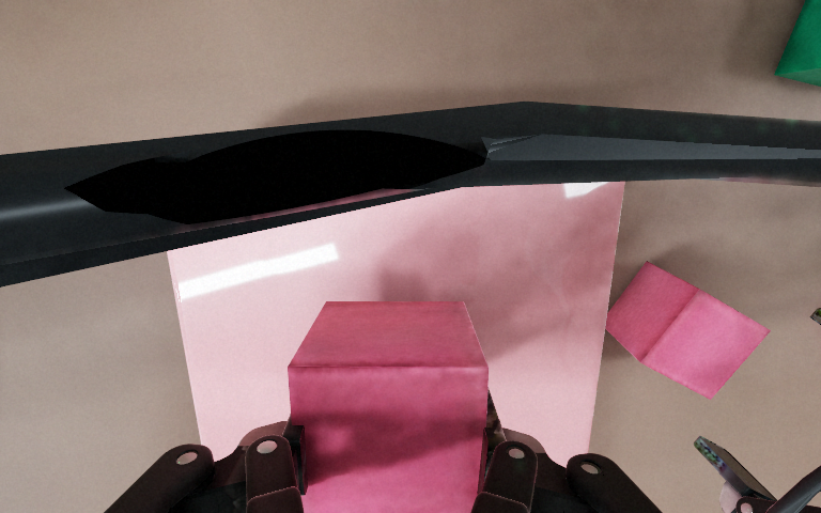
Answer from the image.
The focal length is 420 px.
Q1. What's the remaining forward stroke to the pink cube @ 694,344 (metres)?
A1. 0.105m

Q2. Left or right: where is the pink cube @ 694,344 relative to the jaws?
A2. Right

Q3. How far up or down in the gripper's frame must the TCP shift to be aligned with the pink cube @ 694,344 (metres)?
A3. 0.029m down

